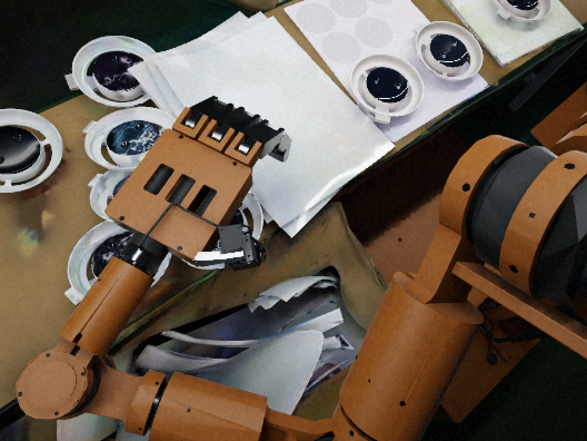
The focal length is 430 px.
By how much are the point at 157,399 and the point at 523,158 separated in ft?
1.35

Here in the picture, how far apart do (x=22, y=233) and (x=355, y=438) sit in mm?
592

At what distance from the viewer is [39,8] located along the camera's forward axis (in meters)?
0.86

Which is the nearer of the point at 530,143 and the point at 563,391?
the point at 563,391

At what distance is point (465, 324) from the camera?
0.33 meters

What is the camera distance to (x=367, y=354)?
0.37 metres

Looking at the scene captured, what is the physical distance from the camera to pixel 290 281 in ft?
2.45

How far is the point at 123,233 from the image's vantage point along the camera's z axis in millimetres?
679

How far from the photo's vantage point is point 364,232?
46.23 inches

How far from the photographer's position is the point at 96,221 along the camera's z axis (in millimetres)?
711

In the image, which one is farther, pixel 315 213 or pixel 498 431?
pixel 498 431

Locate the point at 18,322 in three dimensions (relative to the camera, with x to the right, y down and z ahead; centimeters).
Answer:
(-39.4, 14.5, 64.9)

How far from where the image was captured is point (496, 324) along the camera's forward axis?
1.11 m

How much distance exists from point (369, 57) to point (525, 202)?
0.65 metres

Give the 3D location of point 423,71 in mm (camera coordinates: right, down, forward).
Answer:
(272, -311, 882)

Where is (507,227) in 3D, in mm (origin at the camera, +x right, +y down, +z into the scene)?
(141, 5, 278)

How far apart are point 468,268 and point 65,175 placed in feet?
2.17

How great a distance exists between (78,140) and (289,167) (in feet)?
1.19

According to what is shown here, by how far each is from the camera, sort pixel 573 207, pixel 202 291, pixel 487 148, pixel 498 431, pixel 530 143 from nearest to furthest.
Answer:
1. pixel 573 207
2. pixel 487 148
3. pixel 202 291
4. pixel 498 431
5. pixel 530 143

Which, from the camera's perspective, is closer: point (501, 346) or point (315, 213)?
point (315, 213)

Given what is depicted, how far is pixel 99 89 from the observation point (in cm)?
77.2

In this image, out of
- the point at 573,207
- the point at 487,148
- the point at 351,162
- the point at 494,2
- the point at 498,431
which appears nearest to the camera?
the point at 573,207

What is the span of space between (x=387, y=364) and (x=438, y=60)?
2.323 feet
